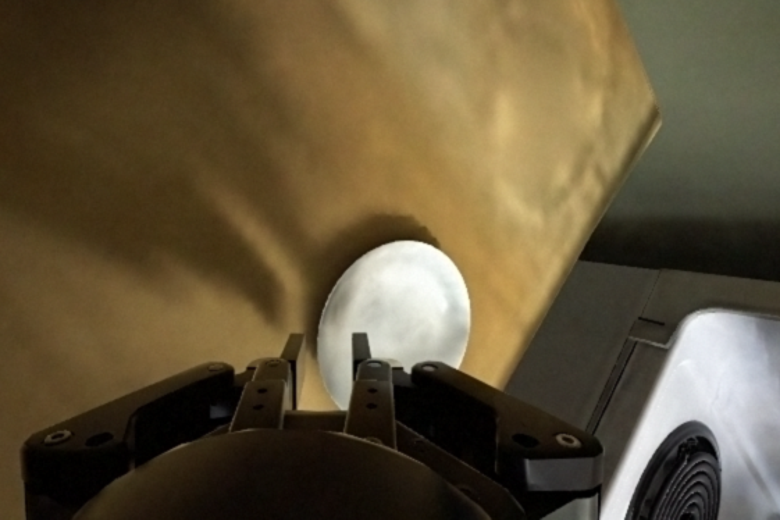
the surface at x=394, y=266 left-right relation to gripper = right
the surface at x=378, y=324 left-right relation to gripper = right
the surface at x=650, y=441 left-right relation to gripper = right
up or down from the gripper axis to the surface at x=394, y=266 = up
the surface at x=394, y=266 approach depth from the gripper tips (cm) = 4.0
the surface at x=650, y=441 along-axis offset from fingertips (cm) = 21.5
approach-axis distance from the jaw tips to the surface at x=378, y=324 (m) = 0.042
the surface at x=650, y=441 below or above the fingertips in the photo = below
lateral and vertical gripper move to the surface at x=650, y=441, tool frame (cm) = right by 33.0 / down by 16.7
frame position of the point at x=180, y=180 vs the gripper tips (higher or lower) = higher
